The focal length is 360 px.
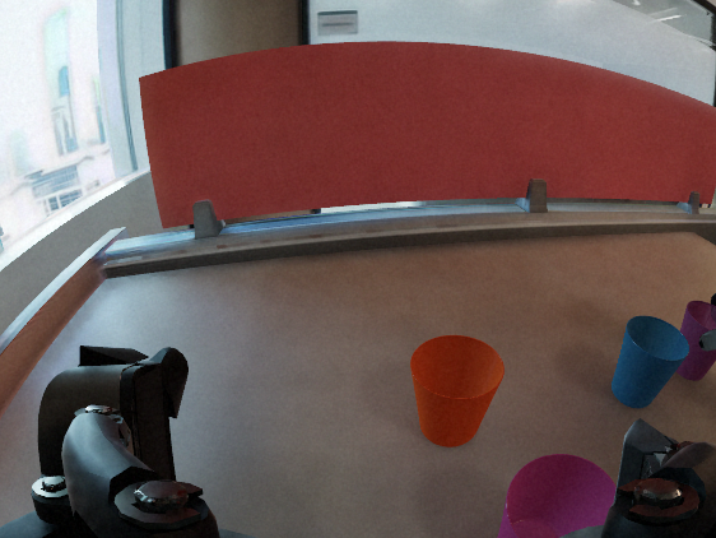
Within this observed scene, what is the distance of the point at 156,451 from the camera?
65mm

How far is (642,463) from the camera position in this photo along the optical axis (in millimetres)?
54

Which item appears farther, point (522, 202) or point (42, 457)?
point (522, 202)

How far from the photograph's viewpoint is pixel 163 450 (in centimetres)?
7.0

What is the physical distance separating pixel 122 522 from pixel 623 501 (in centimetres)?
4.5

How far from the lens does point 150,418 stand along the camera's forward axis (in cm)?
6.6

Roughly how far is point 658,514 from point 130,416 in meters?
0.077

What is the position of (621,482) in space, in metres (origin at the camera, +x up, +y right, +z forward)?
(-0.054, 0.065, 0.062)

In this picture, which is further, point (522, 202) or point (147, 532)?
point (522, 202)

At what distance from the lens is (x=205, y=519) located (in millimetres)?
24

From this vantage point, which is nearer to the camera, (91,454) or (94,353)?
(91,454)

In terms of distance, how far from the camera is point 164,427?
7.3cm

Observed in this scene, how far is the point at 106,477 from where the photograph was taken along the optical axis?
0.079ft

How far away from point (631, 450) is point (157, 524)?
0.307 feet

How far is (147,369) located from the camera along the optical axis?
7.0cm

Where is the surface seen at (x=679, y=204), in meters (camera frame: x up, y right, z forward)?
(0.214, 0.976, 0.780)

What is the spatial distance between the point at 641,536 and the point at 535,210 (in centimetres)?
78.7
